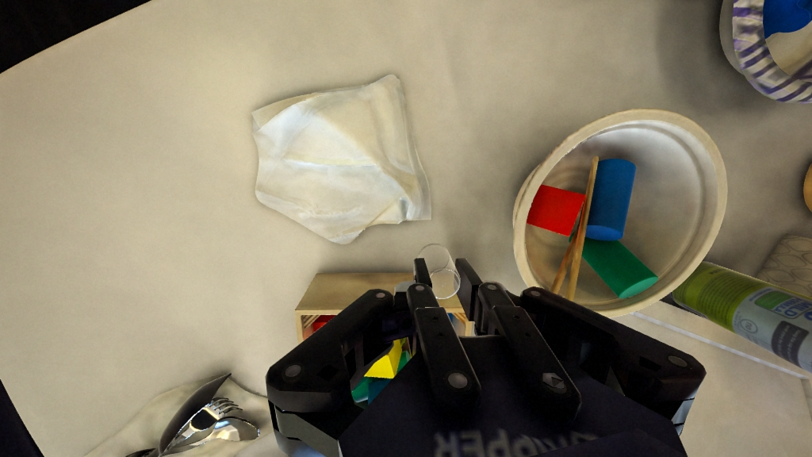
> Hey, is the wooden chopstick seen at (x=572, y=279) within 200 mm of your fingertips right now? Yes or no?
yes
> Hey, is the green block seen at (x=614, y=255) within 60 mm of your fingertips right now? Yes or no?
no
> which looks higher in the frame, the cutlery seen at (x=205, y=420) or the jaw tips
the jaw tips
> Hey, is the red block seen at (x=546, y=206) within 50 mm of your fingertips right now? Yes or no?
no
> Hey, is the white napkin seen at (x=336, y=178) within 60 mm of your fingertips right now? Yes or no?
no
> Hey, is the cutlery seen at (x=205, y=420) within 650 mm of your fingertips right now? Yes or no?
yes
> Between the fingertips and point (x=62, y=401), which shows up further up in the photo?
the fingertips
